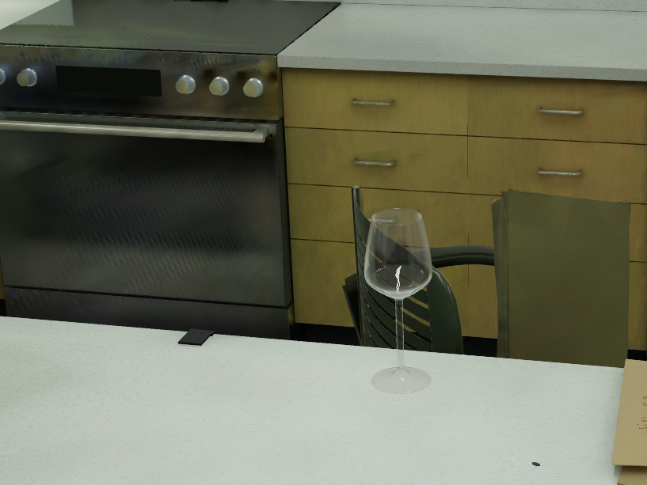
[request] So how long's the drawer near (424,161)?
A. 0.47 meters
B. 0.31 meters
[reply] A
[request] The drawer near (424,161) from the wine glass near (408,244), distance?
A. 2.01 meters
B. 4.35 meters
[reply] A
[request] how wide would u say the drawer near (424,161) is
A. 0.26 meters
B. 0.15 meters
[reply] B
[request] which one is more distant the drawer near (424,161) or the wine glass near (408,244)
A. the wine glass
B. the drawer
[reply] B
